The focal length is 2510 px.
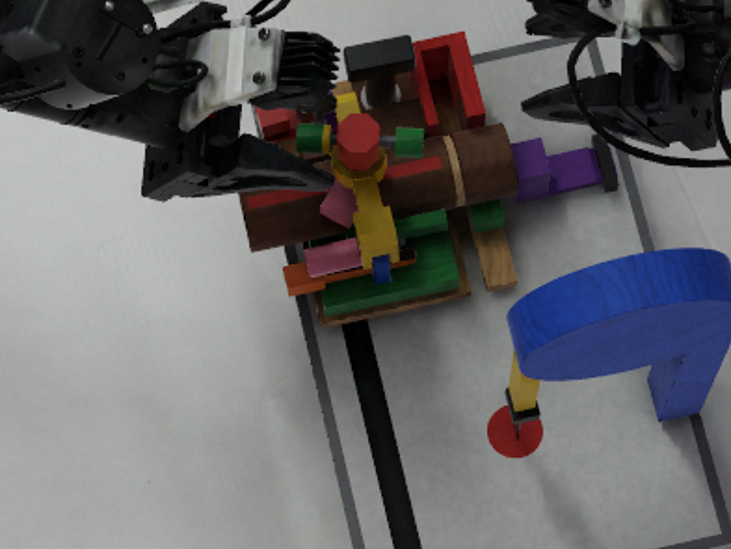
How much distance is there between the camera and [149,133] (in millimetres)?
1388

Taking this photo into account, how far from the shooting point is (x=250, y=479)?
1605 millimetres

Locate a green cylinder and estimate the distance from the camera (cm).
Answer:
[400,144], 144.8 cm

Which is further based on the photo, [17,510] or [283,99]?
[17,510]

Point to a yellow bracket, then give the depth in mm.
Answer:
(371, 209), 1469 mm

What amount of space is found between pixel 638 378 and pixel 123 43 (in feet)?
1.393

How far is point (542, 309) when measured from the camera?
4.270 ft

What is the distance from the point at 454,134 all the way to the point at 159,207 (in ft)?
0.756

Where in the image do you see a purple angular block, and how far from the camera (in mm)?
(540,168), 1538 mm

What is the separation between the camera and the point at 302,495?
5.253ft

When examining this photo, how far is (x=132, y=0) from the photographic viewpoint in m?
1.296

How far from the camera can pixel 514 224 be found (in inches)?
61.95

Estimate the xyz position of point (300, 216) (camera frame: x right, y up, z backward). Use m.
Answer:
(-0.039, 0.035, -1.521)

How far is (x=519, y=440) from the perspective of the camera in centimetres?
153.2

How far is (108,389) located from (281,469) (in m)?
0.125

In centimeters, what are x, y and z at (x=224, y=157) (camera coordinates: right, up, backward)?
(-7.9, 6.6, -140.5)

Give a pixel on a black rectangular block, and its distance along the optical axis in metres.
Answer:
(398, 56), 1.514 metres

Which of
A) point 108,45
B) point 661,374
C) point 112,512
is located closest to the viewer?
point 108,45

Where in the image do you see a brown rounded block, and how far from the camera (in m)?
(484, 159), 1.525 m

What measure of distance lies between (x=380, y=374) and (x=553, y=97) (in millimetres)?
243

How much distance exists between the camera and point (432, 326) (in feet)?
5.099

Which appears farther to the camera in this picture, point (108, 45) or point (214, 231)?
point (214, 231)
